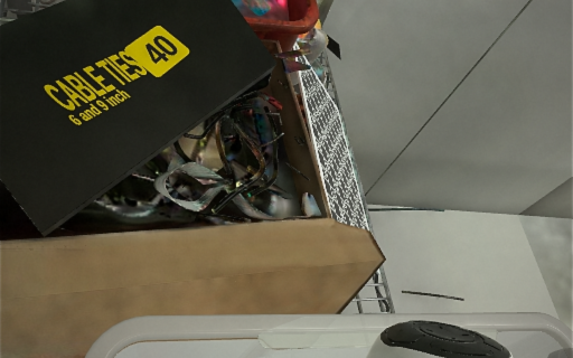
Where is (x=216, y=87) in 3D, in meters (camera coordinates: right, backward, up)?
(-0.062, -0.429, 0.081)

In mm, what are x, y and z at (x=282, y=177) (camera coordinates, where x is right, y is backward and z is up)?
(-4, -520, 2)

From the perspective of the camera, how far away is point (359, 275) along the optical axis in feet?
1.596

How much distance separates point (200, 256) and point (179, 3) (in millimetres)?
226

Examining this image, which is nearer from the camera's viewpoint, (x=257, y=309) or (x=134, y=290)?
(x=134, y=290)

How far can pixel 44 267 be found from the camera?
0.363 meters

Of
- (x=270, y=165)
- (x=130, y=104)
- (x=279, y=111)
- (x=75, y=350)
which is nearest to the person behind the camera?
(x=130, y=104)

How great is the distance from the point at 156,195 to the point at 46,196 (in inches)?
3.82

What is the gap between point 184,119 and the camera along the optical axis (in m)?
0.411

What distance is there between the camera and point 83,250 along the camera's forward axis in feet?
1.228

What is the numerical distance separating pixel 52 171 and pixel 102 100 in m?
0.069

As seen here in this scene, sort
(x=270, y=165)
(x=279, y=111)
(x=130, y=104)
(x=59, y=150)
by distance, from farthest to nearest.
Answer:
(x=279, y=111) → (x=270, y=165) → (x=130, y=104) → (x=59, y=150)

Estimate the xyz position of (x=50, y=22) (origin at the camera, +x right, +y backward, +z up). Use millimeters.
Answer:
(-188, -389, 125)

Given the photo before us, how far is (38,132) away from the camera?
36.5 centimetres

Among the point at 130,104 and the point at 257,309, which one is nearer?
the point at 130,104

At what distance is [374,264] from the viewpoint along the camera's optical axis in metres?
0.478

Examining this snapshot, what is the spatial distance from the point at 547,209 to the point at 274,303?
5.619 feet

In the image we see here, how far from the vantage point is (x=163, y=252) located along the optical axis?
396 millimetres

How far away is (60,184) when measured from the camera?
1.188 feet

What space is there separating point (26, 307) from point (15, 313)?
0.011 metres

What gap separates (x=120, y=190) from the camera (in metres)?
0.424

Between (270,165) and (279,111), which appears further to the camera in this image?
(279,111)

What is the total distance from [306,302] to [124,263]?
19.5 centimetres
